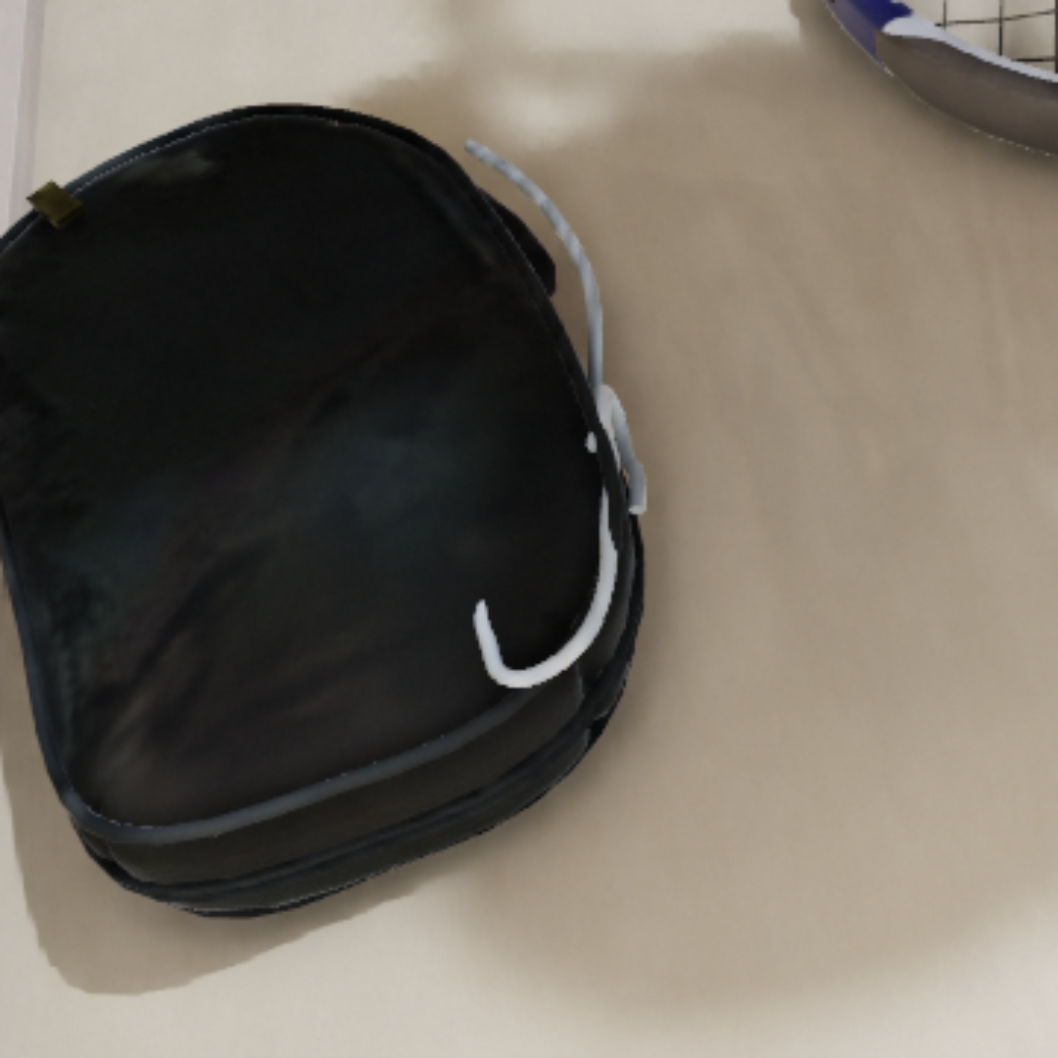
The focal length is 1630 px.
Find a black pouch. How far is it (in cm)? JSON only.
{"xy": [268, 733], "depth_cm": 35.5}
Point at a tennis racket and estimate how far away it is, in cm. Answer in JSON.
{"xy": [912, 48], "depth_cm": 45.0}
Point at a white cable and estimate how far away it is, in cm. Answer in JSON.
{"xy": [624, 448], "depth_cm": 38.5}
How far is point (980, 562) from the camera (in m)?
0.381
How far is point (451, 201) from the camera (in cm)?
42.5
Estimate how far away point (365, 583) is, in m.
0.364
